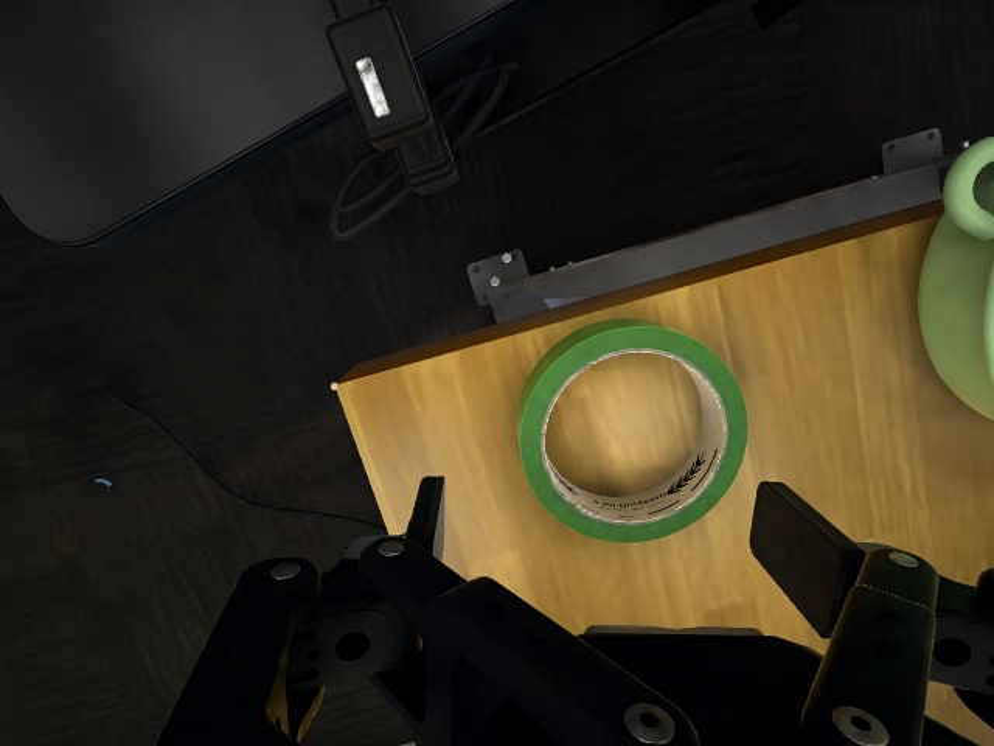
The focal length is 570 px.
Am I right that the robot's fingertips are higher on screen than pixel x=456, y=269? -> No.
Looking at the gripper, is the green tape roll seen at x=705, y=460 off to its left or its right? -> Right.
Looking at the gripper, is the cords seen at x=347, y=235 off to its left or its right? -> Left.
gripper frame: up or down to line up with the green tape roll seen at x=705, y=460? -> Move down.
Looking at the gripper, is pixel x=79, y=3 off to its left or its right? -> Left.
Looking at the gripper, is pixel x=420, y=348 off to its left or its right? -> Left.
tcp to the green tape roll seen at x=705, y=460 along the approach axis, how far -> I'd say 8.3 centimeters.
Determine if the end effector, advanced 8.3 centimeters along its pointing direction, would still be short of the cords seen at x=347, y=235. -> yes
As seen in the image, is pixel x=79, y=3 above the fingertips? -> Yes.
